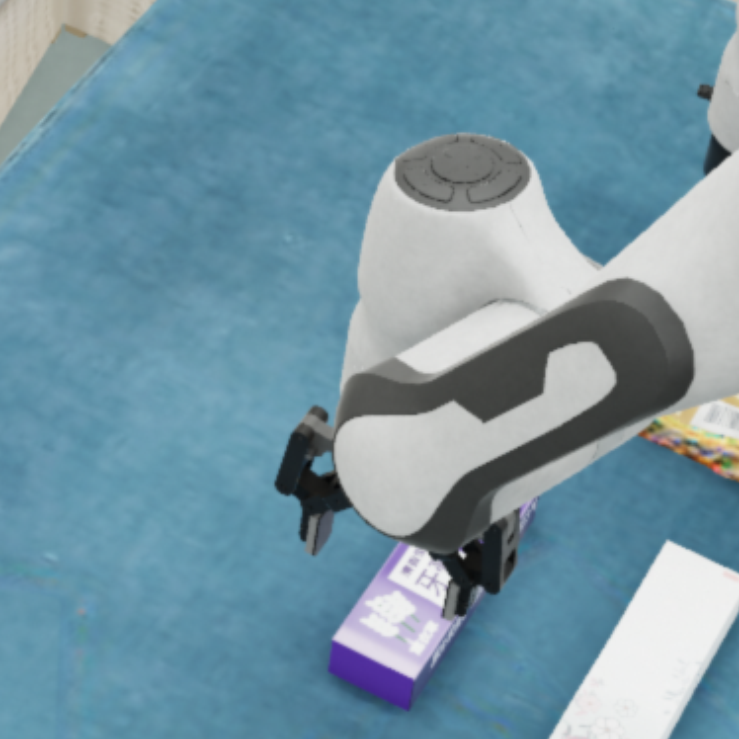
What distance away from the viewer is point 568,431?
4.005ft

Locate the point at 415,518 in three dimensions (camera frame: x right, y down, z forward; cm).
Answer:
(2.3, 7.2, 131.0)

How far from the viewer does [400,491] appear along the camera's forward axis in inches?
51.36

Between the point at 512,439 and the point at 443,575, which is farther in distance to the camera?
the point at 443,575

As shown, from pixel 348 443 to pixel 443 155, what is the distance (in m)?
0.162

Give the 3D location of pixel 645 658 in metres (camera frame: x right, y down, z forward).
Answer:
(0.173, 0.182, 1.696)

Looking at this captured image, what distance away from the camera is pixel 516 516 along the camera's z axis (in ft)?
5.034

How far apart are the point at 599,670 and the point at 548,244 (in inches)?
16.36

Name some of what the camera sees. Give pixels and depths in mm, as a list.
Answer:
- white box (649, 700): 1675 mm

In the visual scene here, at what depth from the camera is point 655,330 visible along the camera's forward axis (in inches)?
45.93

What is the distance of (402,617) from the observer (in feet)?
5.572

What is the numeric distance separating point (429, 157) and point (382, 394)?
0.141 metres

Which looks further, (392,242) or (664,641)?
(664,641)

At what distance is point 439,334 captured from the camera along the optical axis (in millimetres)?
1348

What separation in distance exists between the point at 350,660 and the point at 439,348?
40.8cm

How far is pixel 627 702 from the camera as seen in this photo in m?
1.672

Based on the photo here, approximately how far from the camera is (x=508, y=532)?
1530 millimetres

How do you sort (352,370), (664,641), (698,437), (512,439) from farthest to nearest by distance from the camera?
(698,437) → (664,641) → (352,370) → (512,439)
